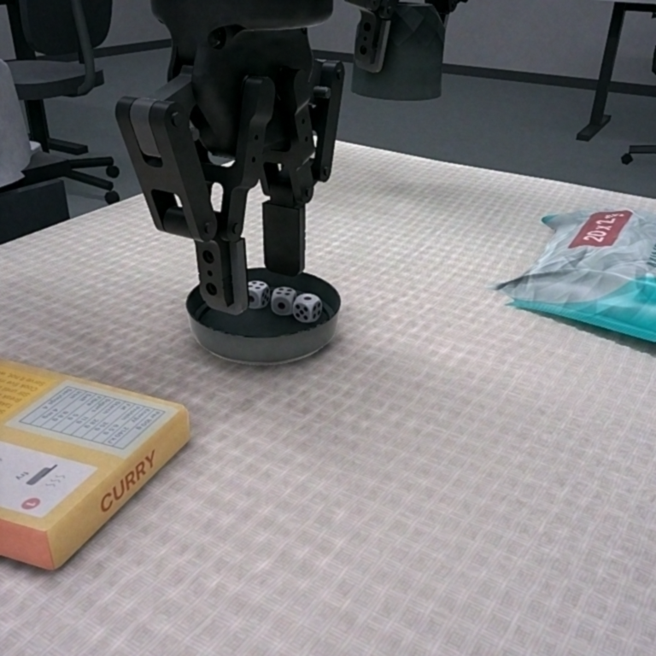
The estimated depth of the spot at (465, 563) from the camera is 0.234 m.
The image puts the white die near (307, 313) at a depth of 0.367 m.
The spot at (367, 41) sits 0.500 m from the camera.
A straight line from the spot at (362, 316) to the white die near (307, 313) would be 0.038 m long.
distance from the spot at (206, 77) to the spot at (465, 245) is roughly 0.270 m
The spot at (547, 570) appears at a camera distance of 0.233 m.
